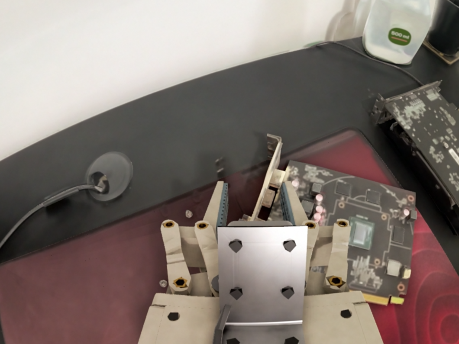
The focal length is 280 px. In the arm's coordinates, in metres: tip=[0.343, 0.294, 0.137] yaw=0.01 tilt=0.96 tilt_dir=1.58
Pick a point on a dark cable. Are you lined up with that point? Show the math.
Dark cable: at (59, 196)
Going straight down, the gripper lands at: (253, 213)
Error right in the picture ≈ -0.197 m
Error up in the picture ≈ 0.004 m
Picture right, in the arm's axes = (cos(yaw), sin(yaw)) = (cos(0.01), sin(0.01)) = (1.000, 0.010)
Picture up, in the arm's axes = (-sin(yaw), cos(yaw)) = (-0.010, 1.000)
Move = error right * picture right + error up * picture up = -0.197 * (1.000, 0.010) + 0.004 * (-0.010, 1.000) = (-0.197, 0.002) m
Goal = tip + move = (0.343, 0.294) + (-0.197, 0.002) = (0.146, 0.296) m
Length of the move = sqrt((-0.197)^2 + 0.002^2) = 0.197 m
Lined up (within 0.02 m)? 0.197 >= 0.02, so no
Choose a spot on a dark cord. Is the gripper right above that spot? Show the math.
Dark cord: at (414, 78)
Going straight down, the gripper lands at: (253, 213)
Error right in the picture ≈ 0.242 m
Error up in the picture ≈ 0.197 m
Picture right, in the arm's axes = (cos(yaw), sin(yaw)) = (cos(0.01), sin(0.01)) = (1.000, 0.010)
Picture up, in the arm's axes = (-sin(yaw), cos(yaw)) = (-0.010, 1.000)
Move = error right * picture right + error up * picture up = 0.242 * (1.000, 0.010) + 0.197 * (-0.010, 1.000) = (0.240, 0.199) m
Goal = tip + move = (0.343, 0.294) + (0.240, 0.199) = (0.583, 0.493) m
Length of the move = sqrt(0.240^2 + 0.199^2) = 0.312 m
Lined up (within 0.02 m)? 0.312 >= 0.02, so no
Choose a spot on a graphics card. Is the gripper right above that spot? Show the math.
Graphics card: at (437, 143)
Going straight down, the gripper lands at: (253, 213)
Error right in the picture ≈ 0.195 m
Error up in the picture ≈ 0.055 m
Picture right, in the arm's axes = (cos(yaw), sin(yaw)) = (cos(0.01), sin(0.01)) = (1.000, 0.010)
Picture up, in the arm's axes = (-sin(yaw), cos(yaw)) = (-0.010, 1.000)
Move = error right * picture right + error up * picture up = 0.195 * (1.000, 0.010) + 0.055 * (-0.010, 1.000) = (0.194, 0.057) m
Goal = tip + move = (0.343, 0.294) + (0.194, 0.057) = (0.537, 0.351) m
Length of the move = sqrt(0.194^2 + 0.057^2) = 0.202 m
Lined up (within 0.02 m)? 0.202 >= 0.02, so no
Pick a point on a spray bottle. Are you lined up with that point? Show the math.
Spray bottle: at (392, 32)
Going straight down, the gripper lands at: (253, 213)
Error right in the picture ≈ 0.193 m
Error up in the picture ≈ 0.227 m
Picture right, in the arm's axes = (cos(yaw), sin(yaw)) = (cos(0.01), sin(0.01)) = (1.000, 0.010)
Picture up, in the arm's axes = (-sin(yaw), cos(yaw)) = (-0.010, 1.000)
Move = error right * picture right + error up * picture up = 0.193 * (1.000, 0.010) + 0.227 * (-0.010, 1.000) = (0.191, 0.229) m
Goal = tip + move = (0.343, 0.294) + (0.191, 0.229) = (0.534, 0.523) m
Length of the move = sqrt(0.191^2 + 0.229^2) = 0.298 m
Lined up (within 0.02 m)? 0.298 >= 0.02, so no
